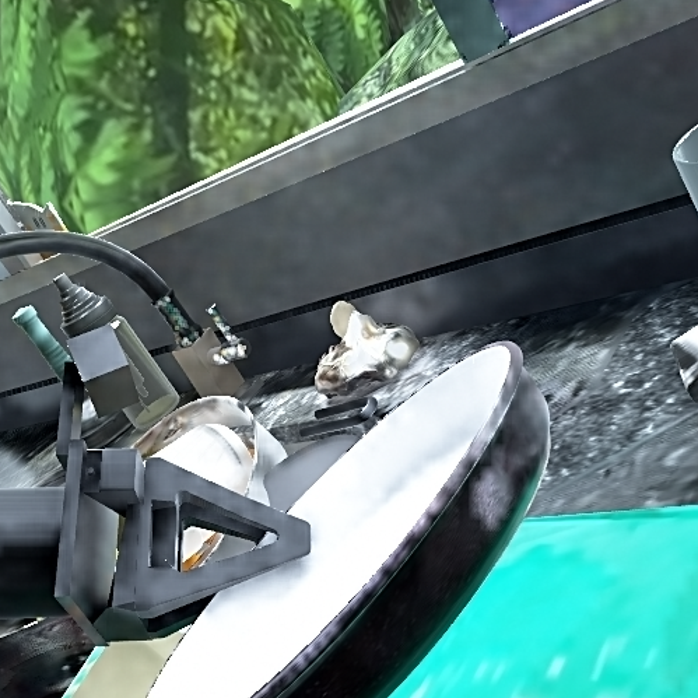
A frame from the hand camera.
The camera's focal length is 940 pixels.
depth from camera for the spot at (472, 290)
749mm
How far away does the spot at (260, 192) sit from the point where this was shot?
839mm
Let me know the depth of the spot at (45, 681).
646mm
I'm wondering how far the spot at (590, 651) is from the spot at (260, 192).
548mm
